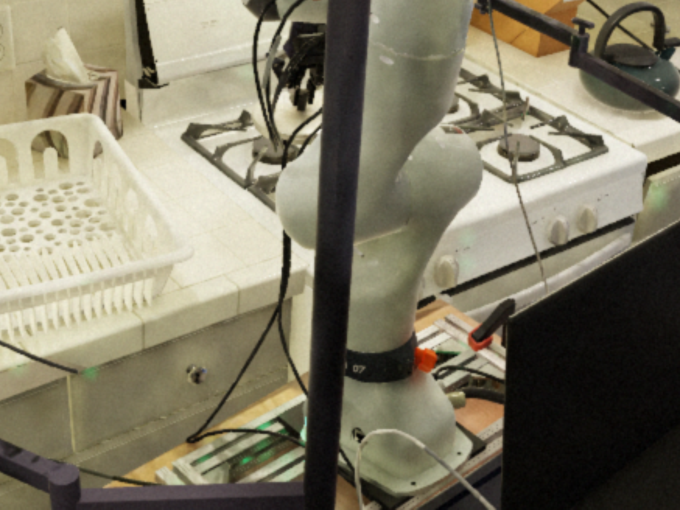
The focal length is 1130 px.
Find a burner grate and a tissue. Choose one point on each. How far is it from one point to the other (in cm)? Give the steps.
Burner grate: pixel (599, 150), depth ≈ 210.2 cm
Tissue: pixel (63, 62), depth ≈ 184.9 cm
Offset in the image plane ≈ 93.7 cm
Depth offset = 210.2 - 184.9 = 25.3 cm
Distance = √(offset in the image plane² + depth offset²) = √(93.7² + 25.3²) = 97.1 cm
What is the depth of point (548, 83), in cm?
234.1
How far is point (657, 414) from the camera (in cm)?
113.8
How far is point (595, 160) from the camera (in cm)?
208.2
